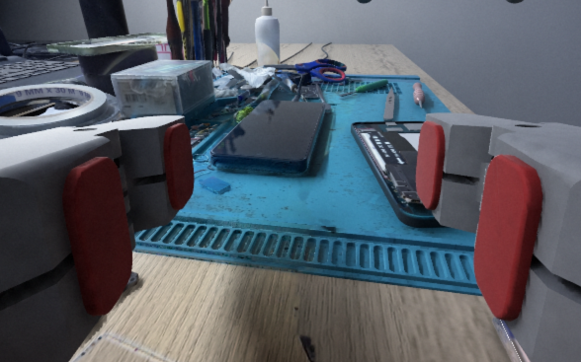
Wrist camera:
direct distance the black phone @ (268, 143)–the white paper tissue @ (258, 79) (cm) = 15
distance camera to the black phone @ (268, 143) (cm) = 25
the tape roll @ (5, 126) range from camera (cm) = 25
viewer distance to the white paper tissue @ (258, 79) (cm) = 38
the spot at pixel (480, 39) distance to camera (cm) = 97
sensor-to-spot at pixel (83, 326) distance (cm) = 6
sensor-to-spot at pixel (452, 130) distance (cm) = 10
